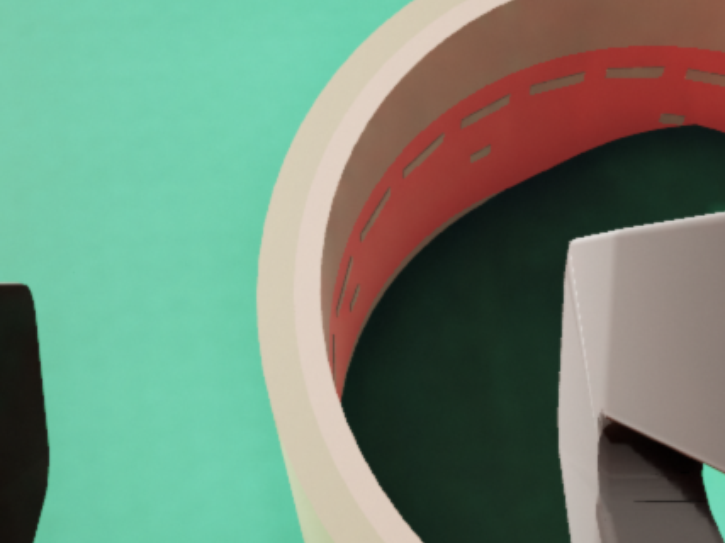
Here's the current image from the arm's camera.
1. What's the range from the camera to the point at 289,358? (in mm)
117
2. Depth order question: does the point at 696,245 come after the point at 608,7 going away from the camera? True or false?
false
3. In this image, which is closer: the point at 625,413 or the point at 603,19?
point at 625,413
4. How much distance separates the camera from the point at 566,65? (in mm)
151
